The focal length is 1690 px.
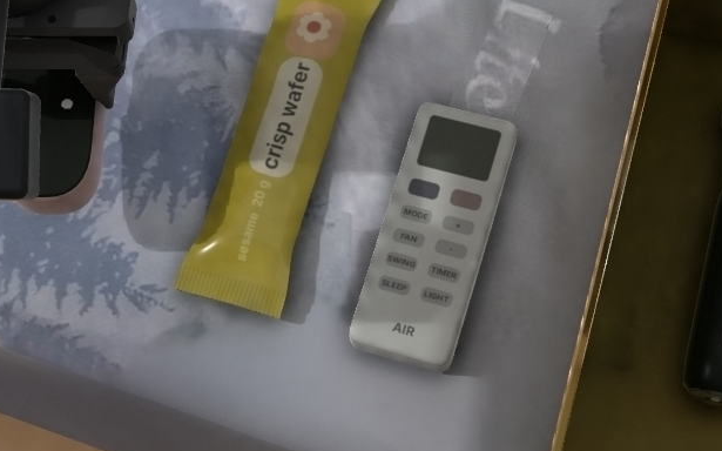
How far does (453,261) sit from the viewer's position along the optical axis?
2.505 ft

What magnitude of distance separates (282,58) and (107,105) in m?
0.093

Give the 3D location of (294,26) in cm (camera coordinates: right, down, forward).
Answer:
(-3.2, -9.5, 80.8)

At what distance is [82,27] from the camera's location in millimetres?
664

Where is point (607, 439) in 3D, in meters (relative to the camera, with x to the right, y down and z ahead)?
(0.107, 0.094, 0.749)

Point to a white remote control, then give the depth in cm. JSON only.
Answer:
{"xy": [439, 280], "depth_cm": 76.1}

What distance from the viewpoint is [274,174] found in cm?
78.3

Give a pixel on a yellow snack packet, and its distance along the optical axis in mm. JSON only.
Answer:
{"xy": [309, 56], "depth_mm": 800}

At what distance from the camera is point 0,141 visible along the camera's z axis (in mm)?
629

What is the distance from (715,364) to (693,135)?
0.391ft

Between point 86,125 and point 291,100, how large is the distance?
0.106 m

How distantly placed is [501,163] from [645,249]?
7.5cm

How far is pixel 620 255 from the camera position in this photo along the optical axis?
77.5cm

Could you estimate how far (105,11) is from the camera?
26.28 inches

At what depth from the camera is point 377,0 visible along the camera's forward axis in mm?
816

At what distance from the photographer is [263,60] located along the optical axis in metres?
0.805
